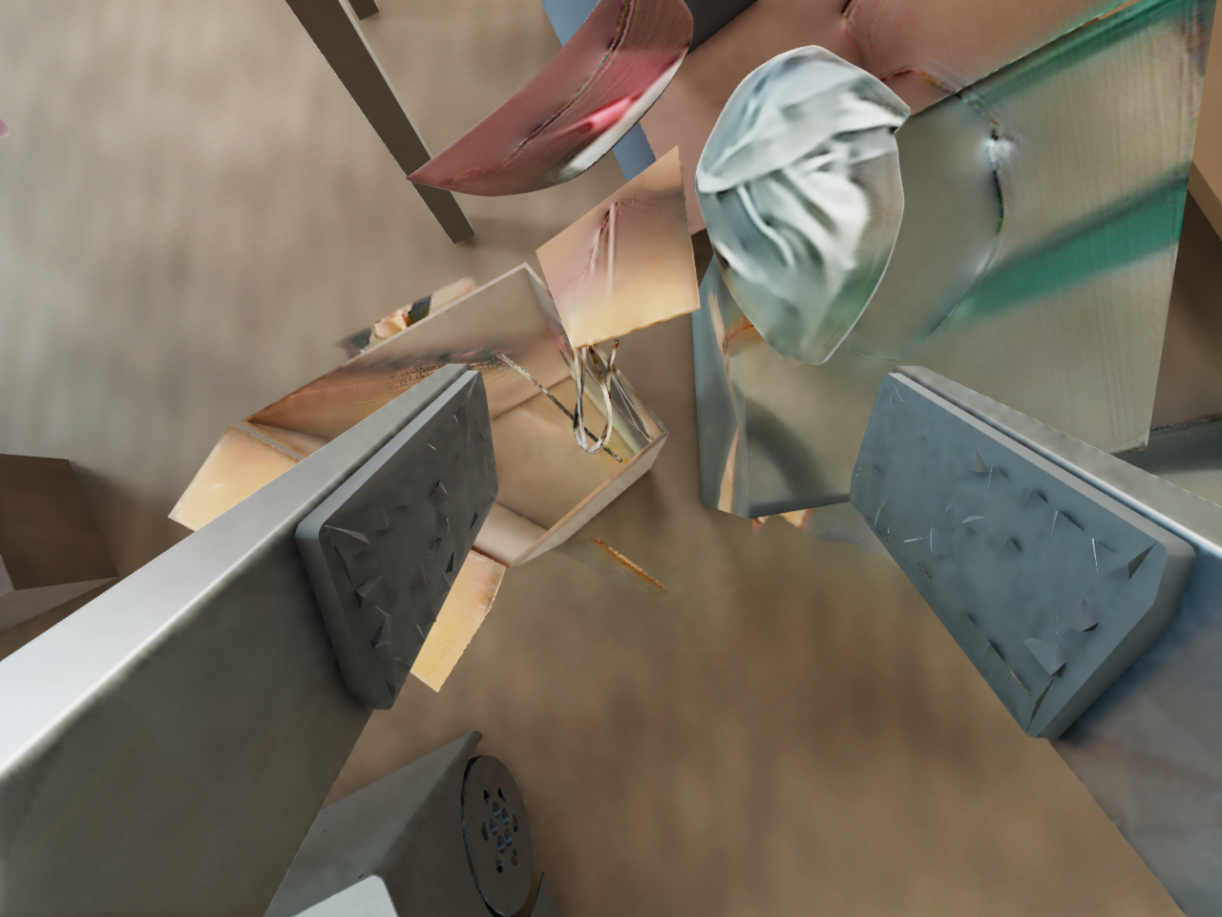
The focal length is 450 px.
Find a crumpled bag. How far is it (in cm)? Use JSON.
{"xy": [776, 223], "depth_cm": 31.7}
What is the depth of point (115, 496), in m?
0.816
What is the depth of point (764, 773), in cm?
71.1
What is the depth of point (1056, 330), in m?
0.408
